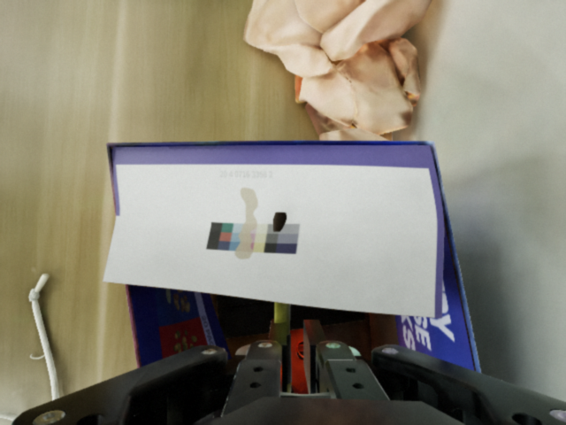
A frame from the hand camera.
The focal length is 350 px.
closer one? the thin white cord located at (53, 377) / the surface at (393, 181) The surface at (393, 181)
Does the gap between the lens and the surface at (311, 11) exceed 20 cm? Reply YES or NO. YES
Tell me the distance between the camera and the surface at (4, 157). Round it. About 40 cm
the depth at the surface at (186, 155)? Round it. About 17 cm
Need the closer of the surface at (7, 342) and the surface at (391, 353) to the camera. The surface at (391, 353)
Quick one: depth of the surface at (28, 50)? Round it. About 41 cm
